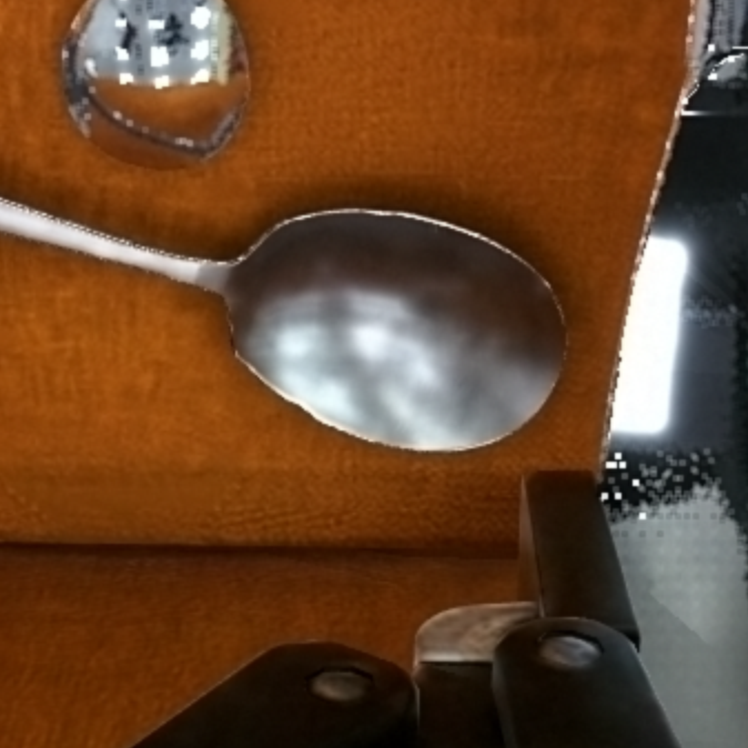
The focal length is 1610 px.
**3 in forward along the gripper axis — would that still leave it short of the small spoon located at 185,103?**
Yes

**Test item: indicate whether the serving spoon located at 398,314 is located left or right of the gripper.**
Left

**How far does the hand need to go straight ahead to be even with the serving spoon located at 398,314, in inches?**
8.5 in

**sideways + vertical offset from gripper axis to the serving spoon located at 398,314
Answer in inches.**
1.1 in left, 1.5 in down

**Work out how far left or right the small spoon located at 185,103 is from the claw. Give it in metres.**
0.075 m left

